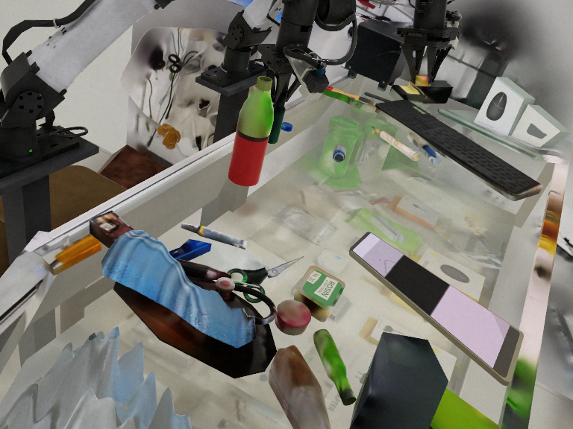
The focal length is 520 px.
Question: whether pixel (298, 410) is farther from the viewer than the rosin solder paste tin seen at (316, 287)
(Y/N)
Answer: N

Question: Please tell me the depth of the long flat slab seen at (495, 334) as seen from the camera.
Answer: In this image, the depth of the long flat slab seen at (495, 334) is roughly 728 millimetres.

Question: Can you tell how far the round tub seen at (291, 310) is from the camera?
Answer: The round tub seen at (291, 310) has a depth from the camera of 661 millimetres.

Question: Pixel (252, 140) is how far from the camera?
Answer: The distance between the lens and pixel (252, 140) is 854 millimetres.

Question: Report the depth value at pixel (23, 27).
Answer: Looking through the camera, pixel (23, 27) is about 740 millimetres away.

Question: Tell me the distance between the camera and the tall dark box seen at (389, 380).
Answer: In this image, the depth of the tall dark box seen at (389, 380) is roughly 532 millimetres.

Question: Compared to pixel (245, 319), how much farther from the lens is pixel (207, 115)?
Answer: Compared with pixel (245, 319), pixel (207, 115) is farther from the lens by 1311 millimetres.

